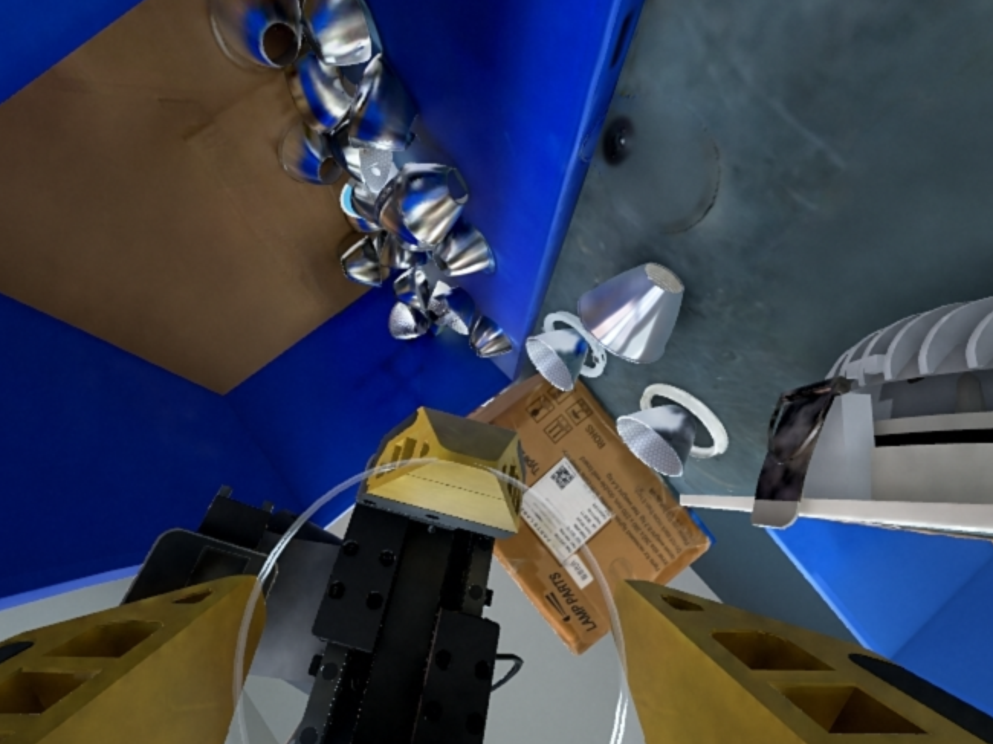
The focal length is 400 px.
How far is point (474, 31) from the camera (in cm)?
24.8
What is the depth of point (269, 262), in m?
0.55
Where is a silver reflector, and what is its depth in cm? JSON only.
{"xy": [617, 310], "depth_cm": 27.9}
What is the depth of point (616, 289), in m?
0.28
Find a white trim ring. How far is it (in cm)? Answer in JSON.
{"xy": [645, 404], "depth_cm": 42.3}
